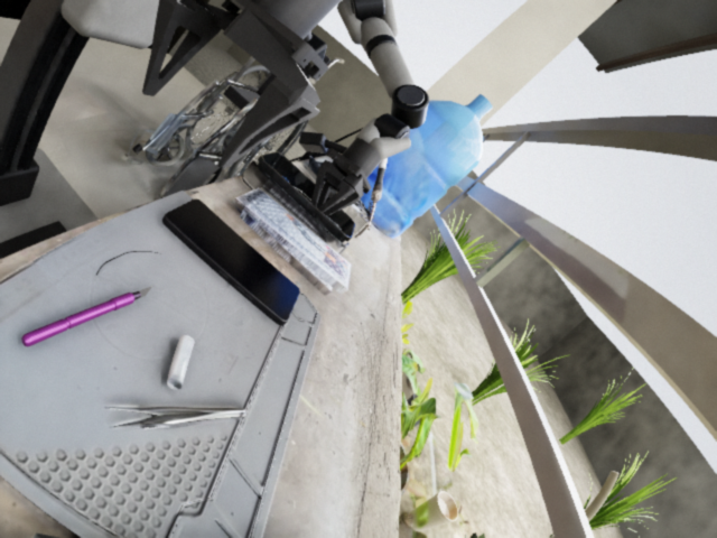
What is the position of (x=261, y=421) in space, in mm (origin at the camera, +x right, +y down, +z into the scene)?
(-72, 114, 252)

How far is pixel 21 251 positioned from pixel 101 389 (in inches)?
4.48

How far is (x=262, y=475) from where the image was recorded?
21.6cm

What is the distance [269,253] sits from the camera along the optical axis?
0.454m

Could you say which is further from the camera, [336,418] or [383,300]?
[383,300]

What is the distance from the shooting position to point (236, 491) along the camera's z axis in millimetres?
193

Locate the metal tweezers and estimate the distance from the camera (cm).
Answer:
[175,414], 19.8 cm

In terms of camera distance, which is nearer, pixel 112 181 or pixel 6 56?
pixel 6 56

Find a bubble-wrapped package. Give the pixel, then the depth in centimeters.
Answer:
(317, 280), 47.9 centimeters

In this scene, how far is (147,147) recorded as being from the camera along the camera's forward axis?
3.787 feet

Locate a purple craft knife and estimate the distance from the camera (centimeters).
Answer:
[78,317], 18.1 centimeters

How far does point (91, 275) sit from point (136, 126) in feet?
5.661

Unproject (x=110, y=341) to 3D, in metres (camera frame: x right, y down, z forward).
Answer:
(-0.160, 0.047, 0.198)

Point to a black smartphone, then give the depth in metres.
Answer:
(255, 276), 0.372 metres

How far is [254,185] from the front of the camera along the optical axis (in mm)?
547

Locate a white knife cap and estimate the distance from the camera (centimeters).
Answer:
(177, 369), 21.7 centimeters

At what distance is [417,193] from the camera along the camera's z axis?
3.147 feet

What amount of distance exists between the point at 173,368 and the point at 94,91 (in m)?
1.938

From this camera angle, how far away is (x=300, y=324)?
0.390m

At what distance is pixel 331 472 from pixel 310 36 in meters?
0.362

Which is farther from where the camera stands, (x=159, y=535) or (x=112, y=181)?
(x=112, y=181)

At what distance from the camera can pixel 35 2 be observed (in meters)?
0.318
